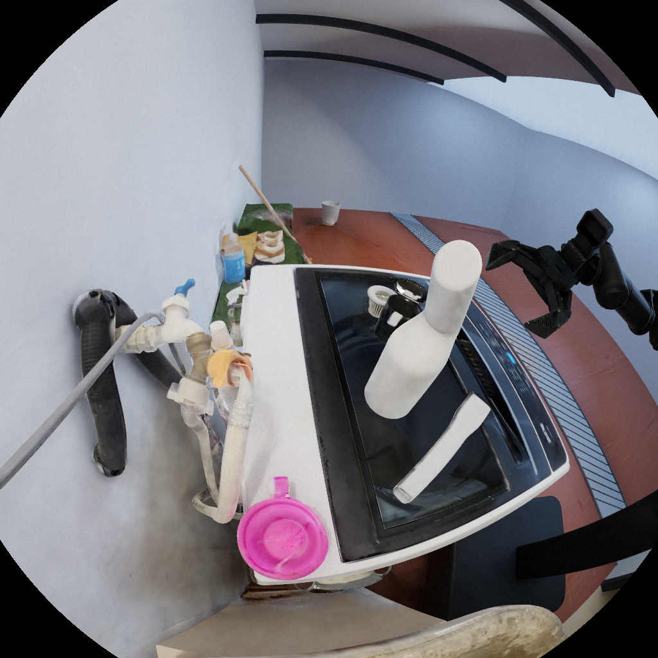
Prompt: Camera-to-white crevice nozzle near <455, 436> range?
Response: about 32.7 cm

Prompt: Depth check: which is nearer the camera, the cream inlet hose near <234, 461> or the grey power cord near <77, 392>?
Response: the grey power cord

Prompt: Let me know the depth of the pink cup near <293, 545>.
Response: about 21.5 cm

